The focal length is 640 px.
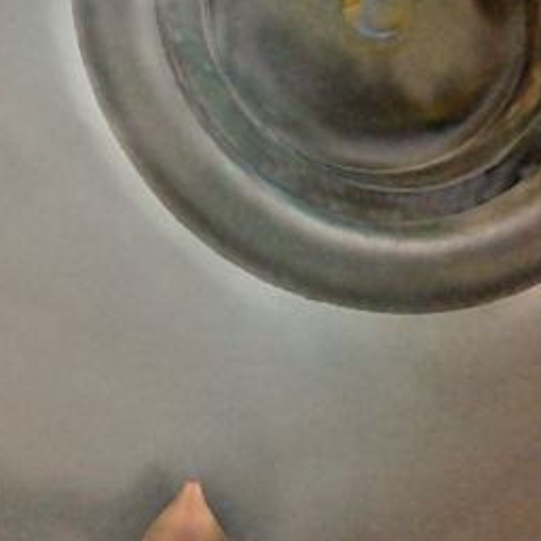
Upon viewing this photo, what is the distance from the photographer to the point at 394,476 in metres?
0.114

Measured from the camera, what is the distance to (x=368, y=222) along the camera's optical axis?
11.3 centimetres

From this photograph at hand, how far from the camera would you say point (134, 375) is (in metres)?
0.104

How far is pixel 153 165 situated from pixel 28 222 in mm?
22

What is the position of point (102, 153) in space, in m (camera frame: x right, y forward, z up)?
(-0.025, 0.095, 0.018)

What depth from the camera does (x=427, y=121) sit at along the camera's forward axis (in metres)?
0.132

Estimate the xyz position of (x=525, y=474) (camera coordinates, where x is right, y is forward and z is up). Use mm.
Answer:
(51, 115, -39)

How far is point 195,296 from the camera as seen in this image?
0.337ft

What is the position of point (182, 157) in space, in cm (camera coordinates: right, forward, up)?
(-1.3, 9.7, 1.8)

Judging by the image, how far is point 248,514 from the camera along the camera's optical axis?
11.3 cm

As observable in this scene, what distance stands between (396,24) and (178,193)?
0.054 m

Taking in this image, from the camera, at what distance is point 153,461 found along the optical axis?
0.353 ft

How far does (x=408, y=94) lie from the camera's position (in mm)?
129

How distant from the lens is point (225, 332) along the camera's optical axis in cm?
10.5

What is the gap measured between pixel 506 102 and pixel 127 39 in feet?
0.261
